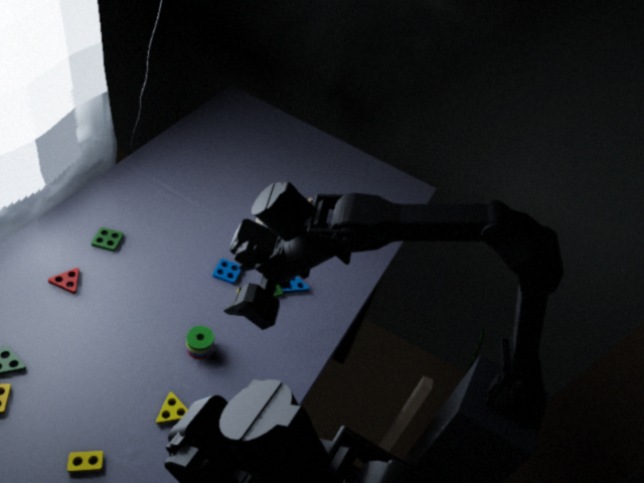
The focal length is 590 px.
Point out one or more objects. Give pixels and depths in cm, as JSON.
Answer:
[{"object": "yellow rectangle", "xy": [85, 463], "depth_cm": 81.9}, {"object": "green square", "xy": [103, 229], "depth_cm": 110.5}, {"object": "yellow triangle", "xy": [170, 396], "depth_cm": 91.0}, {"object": "red triangle", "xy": [63, 284], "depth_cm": 100.7}, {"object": "green ring", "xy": [203, 338], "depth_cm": 97.3}, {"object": "green triangle", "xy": [4, 368], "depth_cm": 88.7}]

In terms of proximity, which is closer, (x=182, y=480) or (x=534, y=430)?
(x=182, y=480)

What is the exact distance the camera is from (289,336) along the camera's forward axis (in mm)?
1040

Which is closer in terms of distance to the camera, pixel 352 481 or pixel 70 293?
pixel 70 293

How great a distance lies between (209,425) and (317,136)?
41.81 inches

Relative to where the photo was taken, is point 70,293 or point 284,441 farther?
point 70,293

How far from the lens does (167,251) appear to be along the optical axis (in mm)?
1114

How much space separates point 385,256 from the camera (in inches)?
48.21

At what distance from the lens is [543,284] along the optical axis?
76.2 centimetres

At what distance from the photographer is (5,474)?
2.616 feet

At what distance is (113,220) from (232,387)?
1.381 feet

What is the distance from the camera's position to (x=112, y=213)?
1148 mm

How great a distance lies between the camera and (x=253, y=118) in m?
1.452

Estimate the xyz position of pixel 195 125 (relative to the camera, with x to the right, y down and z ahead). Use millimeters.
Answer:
(-297, -274, 1387)

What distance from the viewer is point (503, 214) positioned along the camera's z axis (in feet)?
2.424

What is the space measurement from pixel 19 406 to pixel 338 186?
771 millimetres

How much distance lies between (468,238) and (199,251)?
1.856 ft

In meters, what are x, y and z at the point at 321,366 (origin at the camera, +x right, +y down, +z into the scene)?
(-0.001, 0.216, 1.011)
